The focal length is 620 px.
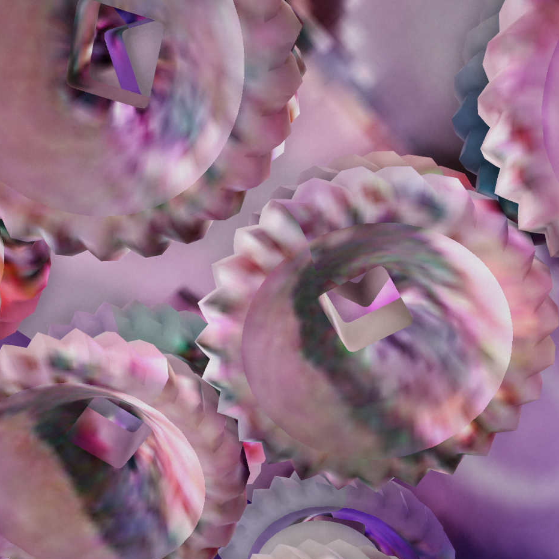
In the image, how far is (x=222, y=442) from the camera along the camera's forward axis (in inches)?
4.55

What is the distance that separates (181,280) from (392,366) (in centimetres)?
6.7

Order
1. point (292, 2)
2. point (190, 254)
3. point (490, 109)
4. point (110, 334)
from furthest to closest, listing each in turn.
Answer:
point (190, 254) > point (292, 2) > point (110, 334) > point (490, 109)

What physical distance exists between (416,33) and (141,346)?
9.0cm

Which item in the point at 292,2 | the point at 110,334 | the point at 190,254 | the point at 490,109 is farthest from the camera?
the point at 190,254

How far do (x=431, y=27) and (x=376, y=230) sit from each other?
63 mm

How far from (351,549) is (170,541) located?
0.123 ft

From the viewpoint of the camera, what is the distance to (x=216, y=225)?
158 mm

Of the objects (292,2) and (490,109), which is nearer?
(490,109)

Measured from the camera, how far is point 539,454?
165 mm

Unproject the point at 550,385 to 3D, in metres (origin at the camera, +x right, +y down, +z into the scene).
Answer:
(0.071, 0.028, 0.163)

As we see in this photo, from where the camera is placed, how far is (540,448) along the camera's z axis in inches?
6.49

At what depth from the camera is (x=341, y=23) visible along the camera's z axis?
138mm

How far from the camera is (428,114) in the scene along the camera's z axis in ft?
0.476

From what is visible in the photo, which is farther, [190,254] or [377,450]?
[190,254]

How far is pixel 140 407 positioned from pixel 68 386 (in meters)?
0.014

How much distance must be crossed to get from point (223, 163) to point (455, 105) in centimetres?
7.3

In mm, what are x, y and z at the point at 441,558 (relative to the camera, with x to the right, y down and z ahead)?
(40, 68, 152)

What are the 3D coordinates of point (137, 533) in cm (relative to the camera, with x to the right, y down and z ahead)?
(-3.0, 5.3, 13.0)

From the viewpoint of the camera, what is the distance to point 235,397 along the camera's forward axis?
0.110 meters

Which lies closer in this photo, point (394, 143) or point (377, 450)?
point (377, 450)

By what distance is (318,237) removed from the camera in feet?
0.325

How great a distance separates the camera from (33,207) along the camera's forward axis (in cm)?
9.8
